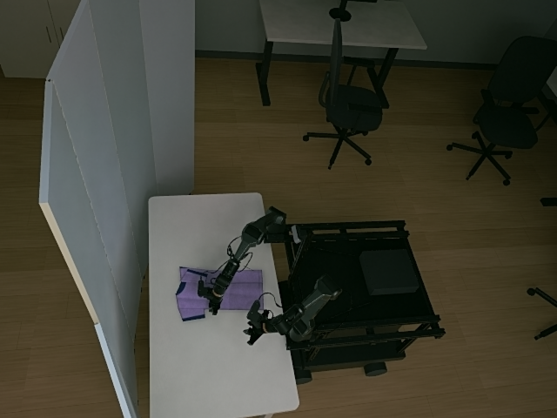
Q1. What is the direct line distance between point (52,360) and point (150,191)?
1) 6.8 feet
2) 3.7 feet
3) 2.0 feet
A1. 2)

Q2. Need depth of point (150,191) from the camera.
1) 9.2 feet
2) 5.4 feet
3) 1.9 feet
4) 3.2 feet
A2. 1)

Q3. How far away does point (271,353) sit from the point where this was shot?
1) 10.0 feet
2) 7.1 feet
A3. 2)

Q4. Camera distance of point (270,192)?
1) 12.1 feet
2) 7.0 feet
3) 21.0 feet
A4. 1)

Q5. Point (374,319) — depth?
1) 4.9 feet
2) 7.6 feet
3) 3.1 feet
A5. 2)

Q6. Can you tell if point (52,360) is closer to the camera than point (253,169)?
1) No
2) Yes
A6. 2)

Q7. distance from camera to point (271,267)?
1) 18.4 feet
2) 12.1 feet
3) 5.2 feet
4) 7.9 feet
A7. 4)

